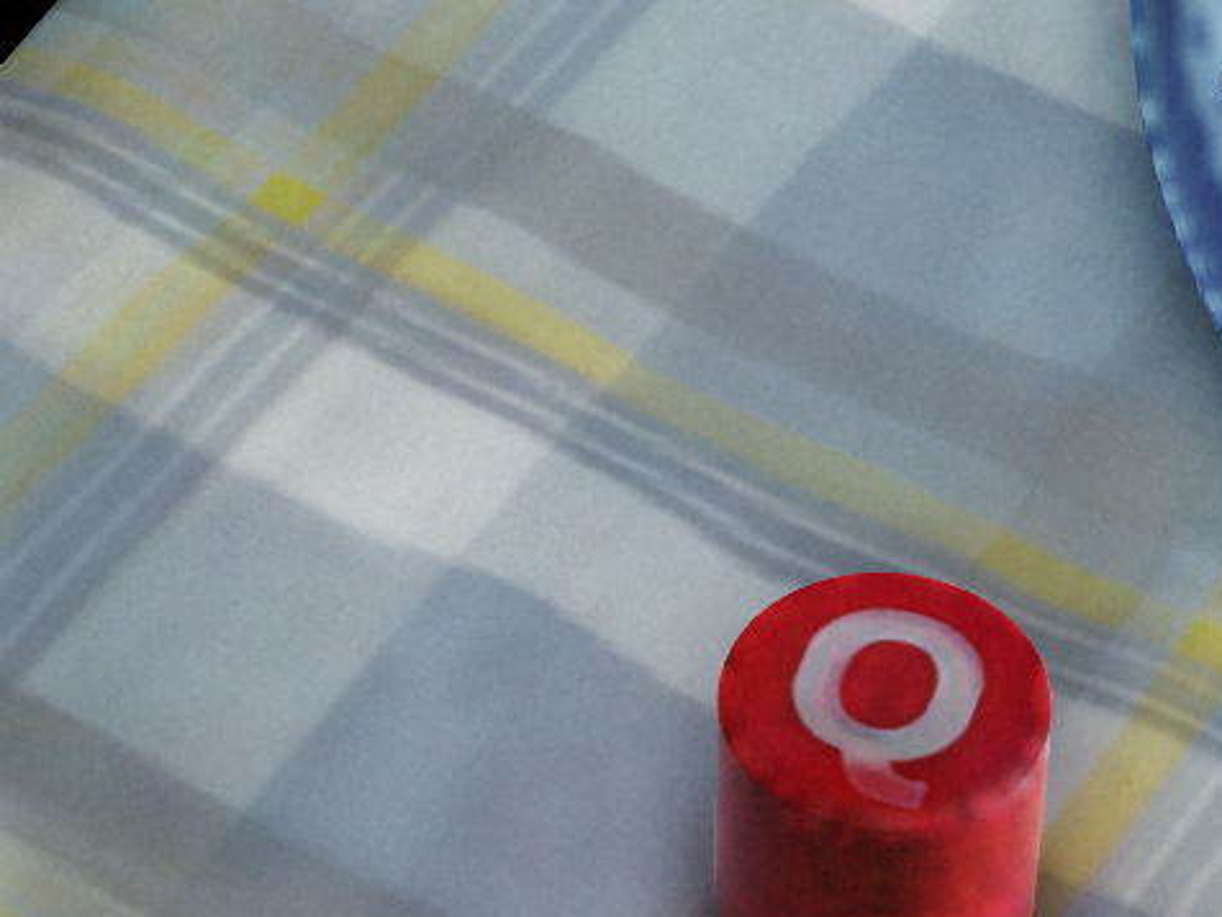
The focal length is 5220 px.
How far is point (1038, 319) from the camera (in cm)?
52.6
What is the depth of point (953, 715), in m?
0.456
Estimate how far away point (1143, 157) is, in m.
0.541
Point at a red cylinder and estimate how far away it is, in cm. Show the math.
Pixel: (851, 843)
Edges: (716, 792), (1044, 800)
Size in pixels = √((1044 - 716)² + (800 - 792)²) = 328 px
Physical size ≈ 2.9 cm
Depth = focal length × physical size / size in pixels = 5220 × 2.9 / 328 = 46.2 cm
